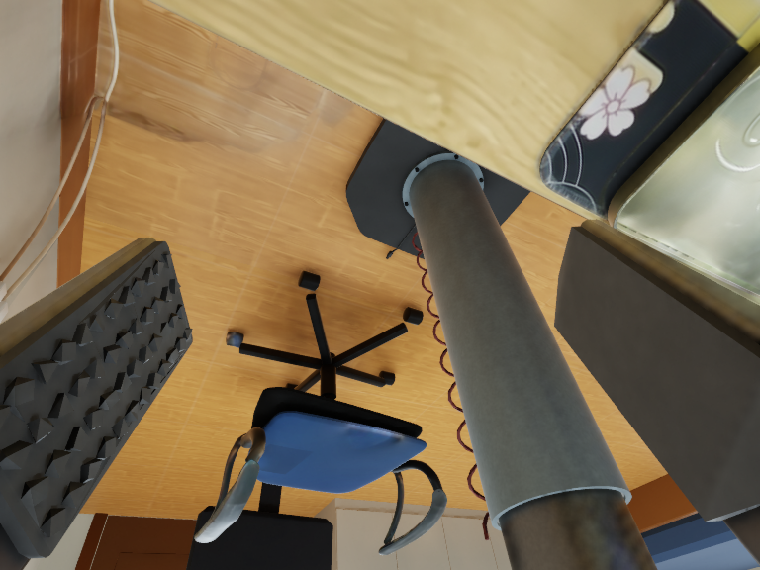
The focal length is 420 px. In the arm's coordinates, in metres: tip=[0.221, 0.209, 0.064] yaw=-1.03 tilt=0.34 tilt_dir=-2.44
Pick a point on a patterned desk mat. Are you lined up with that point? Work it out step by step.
Patterned desk mat: pixel (618, 111)
Spot straight below the gripper: (345, 56)
Error right in the picture: about 0.151 m
Error up in the picture: about -0.035 m
Picture right, in the arm's axes = (cos(yaw), sin(yaw)) = (cos(-1.03), sin(-1.03)) = (0.515, -0.857)
Picture up, in the arm's axes = (-sin(yaw), cos(yaw)) = (0.857, 0.515)
Move = error right * picture right + error up * picture up = 0.151 * (0.515, -0.857) + (-0.035) * (0.857, 0.515) = (0.048, -0.147) m
New position = tip + move = (0.221, 0.209) + (0.048, -0.147) = (0.269, 0.062) m
Length of the move = sqrt(0.048^2 + (-0.147)^2) = 0.155 m
Lined up (within 0.02 m)? 0.155 >= 0.02, so no
